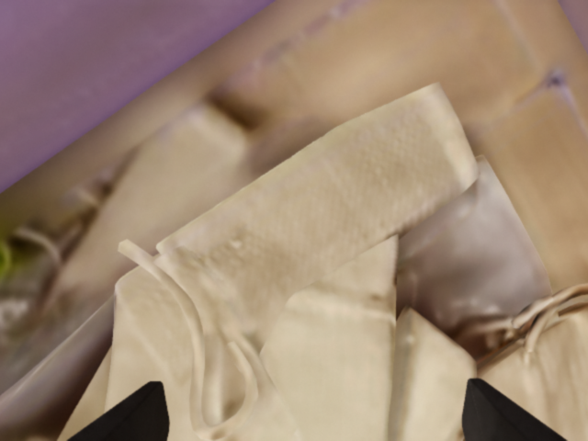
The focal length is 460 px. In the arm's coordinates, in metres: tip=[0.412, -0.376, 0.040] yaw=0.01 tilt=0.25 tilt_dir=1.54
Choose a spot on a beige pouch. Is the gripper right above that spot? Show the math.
Beige pouch: at (344, 373)
Where the gripper would land: (315, 383)
Gap right in the image ≈ 0.007 m
Gap up in the image ≈ 0.003 m
Image right, in the arm's axes = (cos(yaw), sin(yaw)) = (cos(0.01), sin(0.01)) = (1.000, 0.010)
Image up, in the arm's axes = (-sin(yaw), cos(yaw)) = (-0.010, 1.000)
Move = gap right × image right + gap up × image up = 0.007 × (1.000, 0.010) + 0.003 × (-0.010, 1.000) = (0.007, 0.003) m
New position = tip + move = (0.412, -0.376) + (0.007, 0.003) = (0.419, -0.373) m
Length of the move = √(0.007² + 0.003²) = 0.008 m
Lined up (within 0.02 m)? 0.008 < 0.02, so yes
